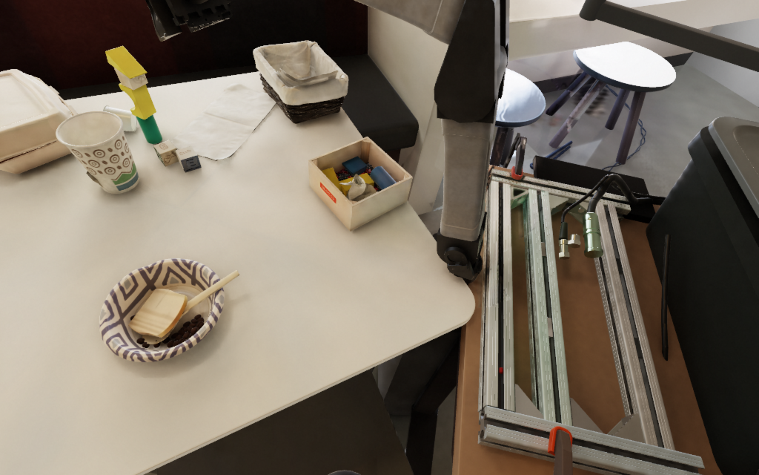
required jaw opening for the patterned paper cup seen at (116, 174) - 0.083 m
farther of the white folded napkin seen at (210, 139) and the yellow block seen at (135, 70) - The white folded napkin
